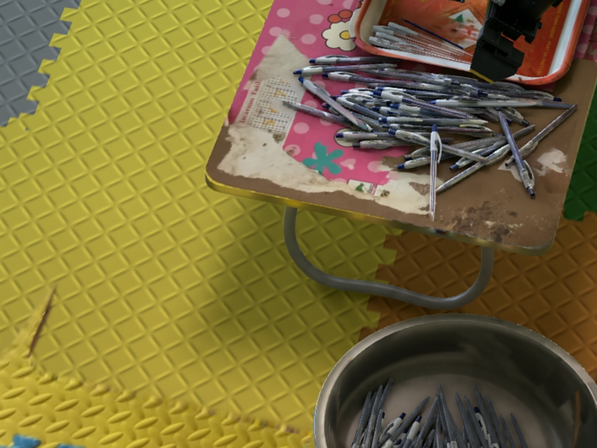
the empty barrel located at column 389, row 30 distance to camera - 3.35 meters.
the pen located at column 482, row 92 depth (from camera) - 3.25 meters.
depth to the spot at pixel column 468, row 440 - 3.22 meters.
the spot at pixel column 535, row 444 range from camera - 3.22 meters.
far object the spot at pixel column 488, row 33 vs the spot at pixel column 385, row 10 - The spot at pixel column 385, row 10.
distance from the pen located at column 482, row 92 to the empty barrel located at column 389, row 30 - 0.19 meters.
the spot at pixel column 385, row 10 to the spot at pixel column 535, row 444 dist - 0.67 meters.
